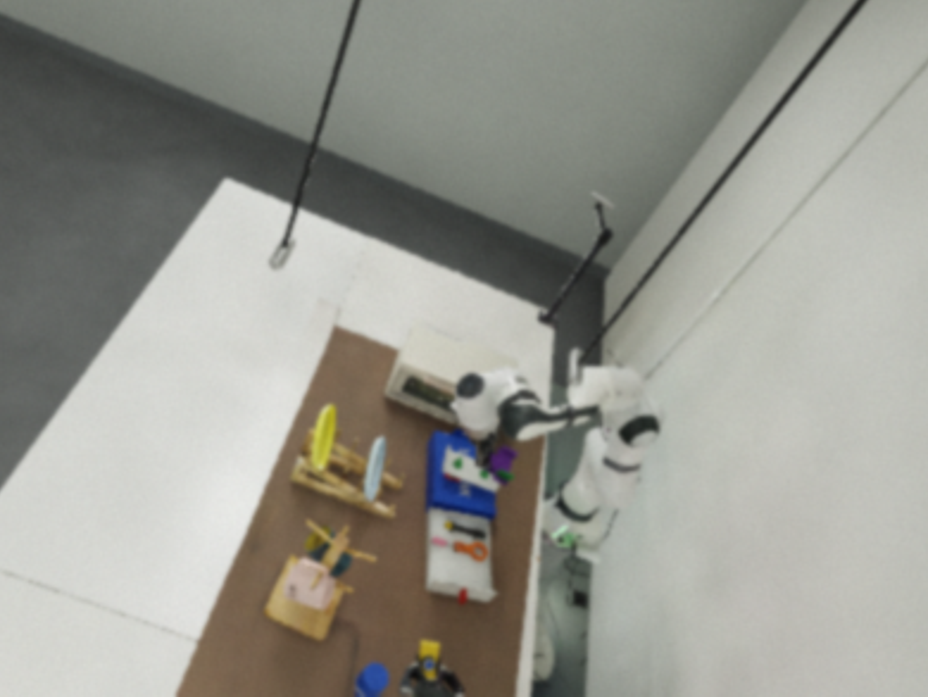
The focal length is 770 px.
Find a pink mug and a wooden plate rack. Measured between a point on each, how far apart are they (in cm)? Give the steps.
Pink mug: at (296, 576), depth ≈ 179.2 cm
Wooden plate rack: at (355, 460), depth ≈ 222.4 cm
Gap in the image plane ≈ 22.7 cm
Depth gap = 222.4 - 179.2 = 43.2 cm
Distance = √(gap in the image plane² + depth gap²) = √(22.7² + 43.2²) = 48.8 cm
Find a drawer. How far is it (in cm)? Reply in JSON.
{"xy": [453, 574], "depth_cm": 213.6}
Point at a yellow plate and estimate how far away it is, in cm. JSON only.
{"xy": [329, 424], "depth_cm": 219.9}
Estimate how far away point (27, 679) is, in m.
1.668
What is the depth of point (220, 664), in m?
1.799
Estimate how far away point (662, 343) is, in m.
3.414
